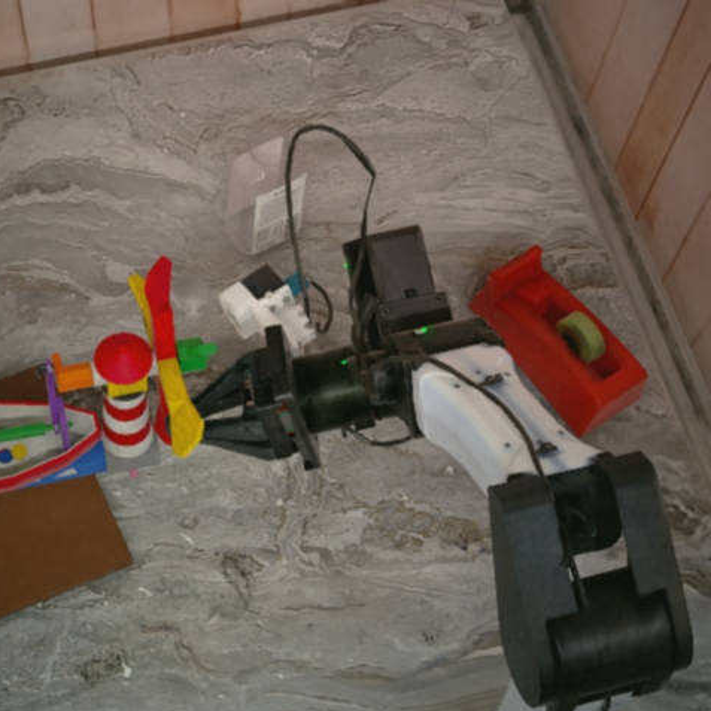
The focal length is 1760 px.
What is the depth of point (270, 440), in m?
1.24
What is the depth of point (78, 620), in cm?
136.8
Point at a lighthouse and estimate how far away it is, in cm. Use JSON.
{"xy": [119, 358], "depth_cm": 122.2}
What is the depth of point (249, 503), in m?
1.42
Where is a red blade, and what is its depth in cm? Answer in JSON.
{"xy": [164, 339], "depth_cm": 122.6}
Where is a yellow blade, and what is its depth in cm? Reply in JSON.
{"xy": [187, 425], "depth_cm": 119.7}
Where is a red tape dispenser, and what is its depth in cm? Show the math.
Pixel: (619, 376)
Edge pixels: (497, 268), (619, 412)
Size in pixels = √((619 − 497)² + (412 − 268)²) = 189 px
Physical size ≈ 15.5 cm
Depth = focal length × physical size / size in pixels = 1760 × 15.5 / 189 = 144.3 cm
